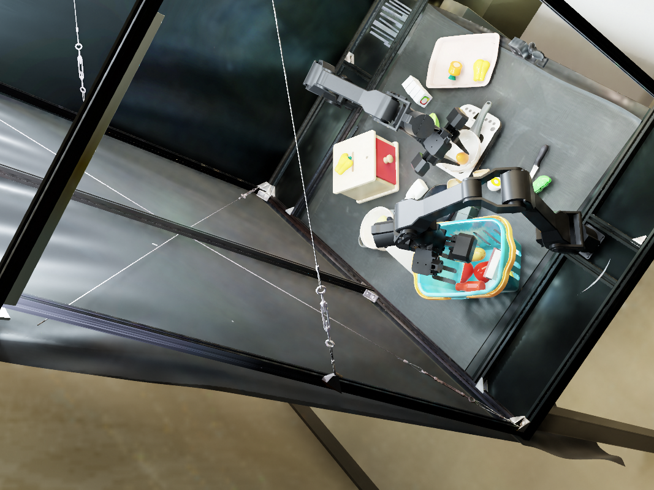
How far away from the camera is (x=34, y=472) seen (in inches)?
87.64

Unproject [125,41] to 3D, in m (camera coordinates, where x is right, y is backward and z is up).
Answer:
(-0.230, -1.016, 0.232)

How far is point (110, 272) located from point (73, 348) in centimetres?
32.5

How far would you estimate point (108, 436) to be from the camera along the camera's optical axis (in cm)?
255.8

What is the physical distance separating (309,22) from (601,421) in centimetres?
140.7

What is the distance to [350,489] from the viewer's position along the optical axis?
3.084 m

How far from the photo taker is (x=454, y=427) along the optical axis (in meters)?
1.791

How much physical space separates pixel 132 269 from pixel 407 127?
31.07 inches

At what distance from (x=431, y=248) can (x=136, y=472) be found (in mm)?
1114

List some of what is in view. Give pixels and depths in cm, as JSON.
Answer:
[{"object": "drawer box", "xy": [372, 180], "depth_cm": 236.5}]

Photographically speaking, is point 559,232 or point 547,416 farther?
point 547,416

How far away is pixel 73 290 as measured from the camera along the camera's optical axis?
1.401 m

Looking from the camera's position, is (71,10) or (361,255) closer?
(71,10)

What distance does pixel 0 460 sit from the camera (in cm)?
219.7

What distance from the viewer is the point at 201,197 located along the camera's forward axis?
2382mm

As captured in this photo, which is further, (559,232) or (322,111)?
(322,111)

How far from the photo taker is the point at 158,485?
246.9 centimetres

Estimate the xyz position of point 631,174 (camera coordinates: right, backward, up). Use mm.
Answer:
(680, -1960, 157)
